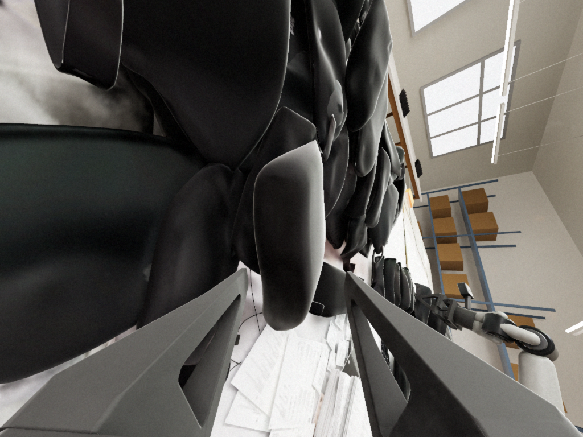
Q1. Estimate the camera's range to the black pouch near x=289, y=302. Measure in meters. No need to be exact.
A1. About 0.13 m.

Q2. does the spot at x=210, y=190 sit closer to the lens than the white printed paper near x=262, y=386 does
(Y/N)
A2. Y

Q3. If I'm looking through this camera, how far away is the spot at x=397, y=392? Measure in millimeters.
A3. Around 73 mm.

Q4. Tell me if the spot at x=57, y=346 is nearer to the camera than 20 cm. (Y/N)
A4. Y

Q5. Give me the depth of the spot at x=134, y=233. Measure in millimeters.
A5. Approximately 97 mm.

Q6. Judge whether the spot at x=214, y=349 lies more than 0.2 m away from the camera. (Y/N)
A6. N

